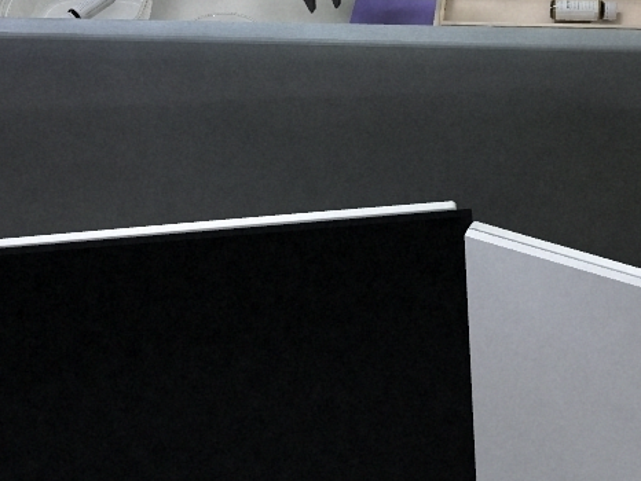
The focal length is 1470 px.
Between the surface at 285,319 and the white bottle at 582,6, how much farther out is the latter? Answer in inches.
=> My estimate is 30.9 inches.
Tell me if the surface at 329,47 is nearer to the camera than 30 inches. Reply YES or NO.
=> NO
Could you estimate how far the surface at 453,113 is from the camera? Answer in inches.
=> It's roughly 46.2 inches from the lens.
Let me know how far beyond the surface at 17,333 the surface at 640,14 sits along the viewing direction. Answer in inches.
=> 31.3 inches behind.
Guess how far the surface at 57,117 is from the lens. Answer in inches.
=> Somewhere near 49.0 inches.
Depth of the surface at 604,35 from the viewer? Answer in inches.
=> The camera is 43.7 inches from the surface at 604,35.
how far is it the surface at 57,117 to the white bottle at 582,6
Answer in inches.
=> Estimated: 29.2 inches.
